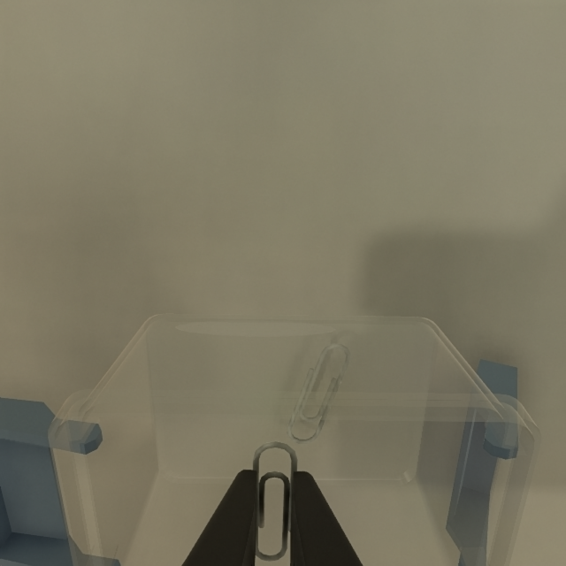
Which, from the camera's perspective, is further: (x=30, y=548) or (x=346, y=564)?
(x=30, y=548)

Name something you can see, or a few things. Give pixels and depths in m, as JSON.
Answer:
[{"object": "paperclip", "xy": [286, 513], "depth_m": 0.108}]

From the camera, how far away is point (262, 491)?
106mm

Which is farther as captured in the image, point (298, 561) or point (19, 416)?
point (19, 416)

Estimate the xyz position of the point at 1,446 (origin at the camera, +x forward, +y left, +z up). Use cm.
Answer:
(11.4, 5.5, -3.2)

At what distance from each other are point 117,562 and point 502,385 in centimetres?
8.6

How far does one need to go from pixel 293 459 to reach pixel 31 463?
0.174 ft

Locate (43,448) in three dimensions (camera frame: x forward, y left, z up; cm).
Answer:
(11.2, 4.6, -3.2)

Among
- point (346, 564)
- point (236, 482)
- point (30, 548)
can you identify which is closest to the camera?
point (346, 564)

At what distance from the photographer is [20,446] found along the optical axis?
11.3 cm

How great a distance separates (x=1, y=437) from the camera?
10.3 centimetres

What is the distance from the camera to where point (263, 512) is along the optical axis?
10.8 cm

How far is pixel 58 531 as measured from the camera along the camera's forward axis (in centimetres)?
12.2

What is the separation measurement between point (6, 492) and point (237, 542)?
0.066m

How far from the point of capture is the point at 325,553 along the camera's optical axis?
76 mm

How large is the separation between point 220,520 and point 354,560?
21mm

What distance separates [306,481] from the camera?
9.9 centimetres

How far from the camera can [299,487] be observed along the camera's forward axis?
9.7cm
